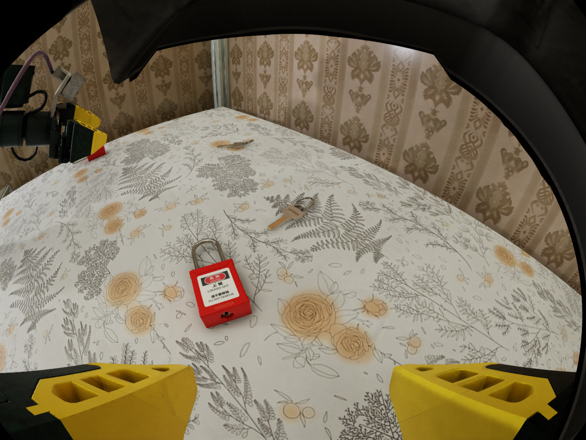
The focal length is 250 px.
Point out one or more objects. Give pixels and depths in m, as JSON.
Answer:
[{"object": "red padlock", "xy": [216, 282], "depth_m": 0.180}, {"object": "metal key", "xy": [291, 209], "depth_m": 0.280}]

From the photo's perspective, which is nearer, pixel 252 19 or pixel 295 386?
pixel 252 19

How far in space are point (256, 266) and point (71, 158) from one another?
31.7 centimetres

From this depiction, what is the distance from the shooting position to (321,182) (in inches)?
13.32

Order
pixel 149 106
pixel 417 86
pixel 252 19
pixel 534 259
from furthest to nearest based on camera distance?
pixel 149 106, pixel 417 86, pixel 534 259, pixel 252 19

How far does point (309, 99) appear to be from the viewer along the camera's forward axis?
1.587 ft

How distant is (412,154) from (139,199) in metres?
0.430

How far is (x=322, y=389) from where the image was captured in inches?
5.39

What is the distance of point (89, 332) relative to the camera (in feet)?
0.478

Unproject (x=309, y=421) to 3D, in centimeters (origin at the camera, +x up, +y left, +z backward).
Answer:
(-12.8, -1.1, -11.9)

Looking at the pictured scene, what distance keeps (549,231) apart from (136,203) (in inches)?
23.72

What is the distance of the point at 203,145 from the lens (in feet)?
1.417

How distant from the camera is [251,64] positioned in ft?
1.846

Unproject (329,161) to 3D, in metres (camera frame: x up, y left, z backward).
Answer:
(0.097, -0.061, -0.392)

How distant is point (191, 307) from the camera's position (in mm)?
181

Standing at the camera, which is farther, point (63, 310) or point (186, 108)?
point (186, 108)

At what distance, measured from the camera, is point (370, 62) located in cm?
34.4

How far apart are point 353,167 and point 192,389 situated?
0.367 meters
